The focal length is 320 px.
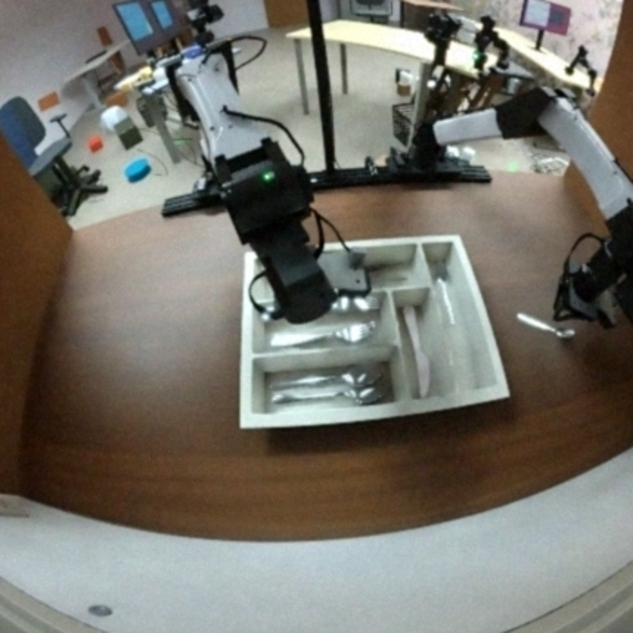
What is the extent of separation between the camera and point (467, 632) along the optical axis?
0.105 m

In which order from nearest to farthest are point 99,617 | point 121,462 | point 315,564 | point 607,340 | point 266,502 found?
point 99,617 → point 315,564 → point 266,502 → point 121,462 → point 607,340

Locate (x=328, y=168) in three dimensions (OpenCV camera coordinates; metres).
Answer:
(0.032, -0.357, 0.716)

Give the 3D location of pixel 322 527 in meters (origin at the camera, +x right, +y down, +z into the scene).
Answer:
(0.014, 0.329, 0.423)

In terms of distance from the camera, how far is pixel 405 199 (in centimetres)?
71.9

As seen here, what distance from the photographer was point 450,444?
1.534ft

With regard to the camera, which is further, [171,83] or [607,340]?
[607,340]

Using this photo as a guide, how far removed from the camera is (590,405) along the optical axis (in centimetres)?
46.1

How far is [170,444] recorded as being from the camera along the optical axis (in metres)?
0.493

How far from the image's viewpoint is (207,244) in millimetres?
696

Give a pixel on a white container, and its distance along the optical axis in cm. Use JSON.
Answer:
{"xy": [458, 360], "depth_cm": 53.0}

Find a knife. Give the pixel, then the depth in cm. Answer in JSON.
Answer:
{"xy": [424, 368], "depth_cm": 52.2}

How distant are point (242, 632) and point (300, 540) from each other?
0.314 m

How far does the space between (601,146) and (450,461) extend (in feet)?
1.741

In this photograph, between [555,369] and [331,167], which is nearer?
[555,369]

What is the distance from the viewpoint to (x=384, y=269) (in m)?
0.627

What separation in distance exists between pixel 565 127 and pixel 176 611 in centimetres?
68.7

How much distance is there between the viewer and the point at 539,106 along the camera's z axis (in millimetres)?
308

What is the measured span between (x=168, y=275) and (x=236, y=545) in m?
0.566
